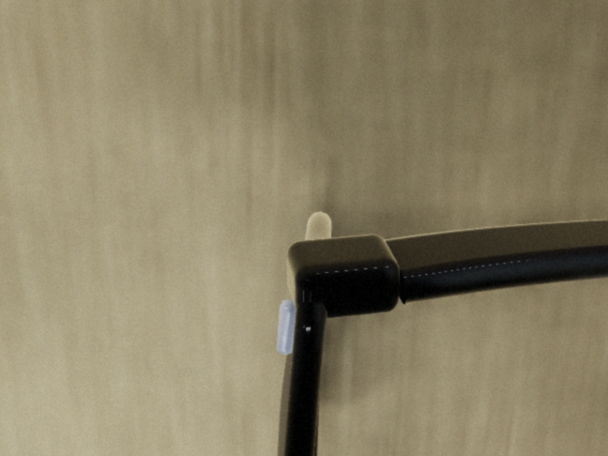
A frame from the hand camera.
Input: Pick the nearer of the dark glasses seen at (x=554, y=251) and the point at (x=17, y=447).
Output: Looks like the dark glasses seen at (x=554, y=251).
Input: What depth would a depth sensor at the camera report for the point at (x=314, y=262)?
Output: It's 9.3 centimetres away.
Input: Does the point at (x=75, y=325) or the point at (x=222, y=8) sit farther from the camera?
Output: I'd go with the point at (x=75, y=325).
Input: What's the depth of the point at (x=297, y=13) in this frame?
Output: Around 13.1 centimetres.
Input: Depth reading at the point at (x=588, y=83)?
Output: Its depth is about 13.6 centimetres.
Input: the point at (x=427, y=59) further than 30 centimetres from cam
Output: no
